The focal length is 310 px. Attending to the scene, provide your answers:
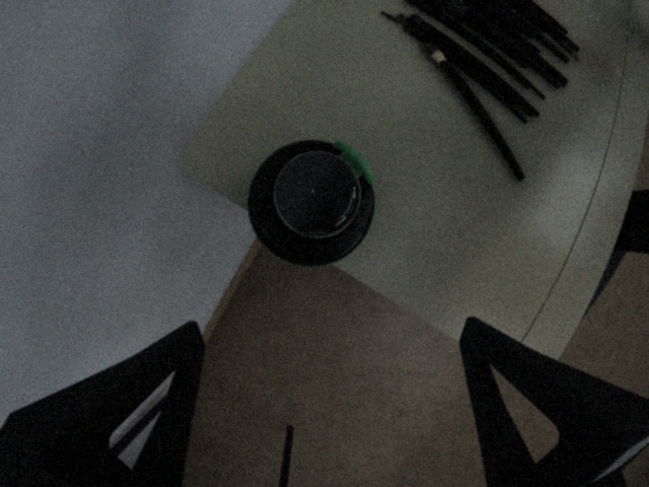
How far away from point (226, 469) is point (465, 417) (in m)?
1.077

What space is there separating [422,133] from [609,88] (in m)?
0.338

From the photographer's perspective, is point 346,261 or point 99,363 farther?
point 99,363

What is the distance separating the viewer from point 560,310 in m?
0.302

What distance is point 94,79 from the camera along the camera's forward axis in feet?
0.452

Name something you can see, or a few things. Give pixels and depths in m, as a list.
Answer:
- black makeup brush (558,77): 0.276 m
- black foundation brush (492,128): 0.280 m

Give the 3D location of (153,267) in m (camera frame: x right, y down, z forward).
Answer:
(-0.229, 0.032, 0.377)

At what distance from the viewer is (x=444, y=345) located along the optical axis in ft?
3.472

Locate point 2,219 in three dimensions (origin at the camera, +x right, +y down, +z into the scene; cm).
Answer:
(-19.5, -1.4, 11.7)

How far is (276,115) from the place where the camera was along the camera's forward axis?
0.967 feet

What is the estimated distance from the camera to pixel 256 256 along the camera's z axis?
1.051m

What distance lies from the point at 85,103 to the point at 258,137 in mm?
176

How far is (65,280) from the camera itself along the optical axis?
8.12 inches

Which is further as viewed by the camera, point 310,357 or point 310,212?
point 310,357

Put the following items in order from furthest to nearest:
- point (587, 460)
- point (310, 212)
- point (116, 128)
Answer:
point (116, 128) > point (310, 212) > point (587, 460)

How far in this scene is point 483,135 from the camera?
29.2cm

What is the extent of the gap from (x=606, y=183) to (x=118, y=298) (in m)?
0.642

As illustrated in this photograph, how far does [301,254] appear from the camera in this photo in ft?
0.578
